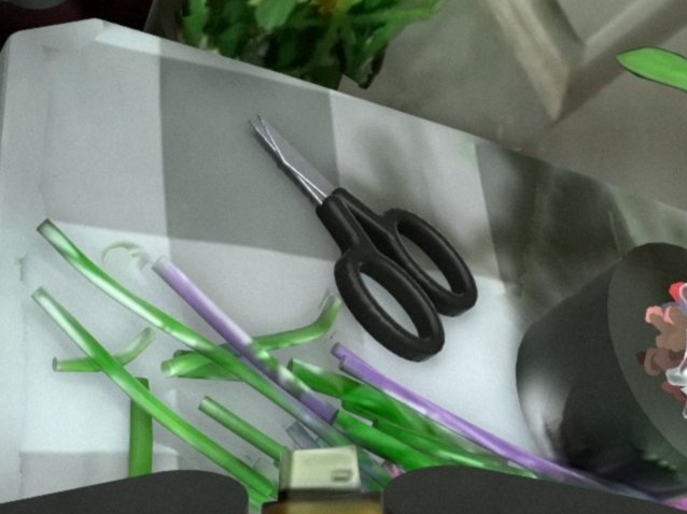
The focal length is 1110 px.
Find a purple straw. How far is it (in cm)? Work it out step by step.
Location: (260, 359)
Edges: (154, 262), (330, 418)
Size in the image = √((330 - 154)² + (418 - 262)²) = 235 px
Physical size ≈ 8.3 cm
Distance = focal length × physical size / size in the image = 1110 × 8.3 / 235 = 39.2 cm
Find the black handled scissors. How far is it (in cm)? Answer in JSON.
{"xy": [372, 247], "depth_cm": 44.0}
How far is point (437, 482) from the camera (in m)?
0.196
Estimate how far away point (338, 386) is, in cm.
39.9
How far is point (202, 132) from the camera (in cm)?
43.6
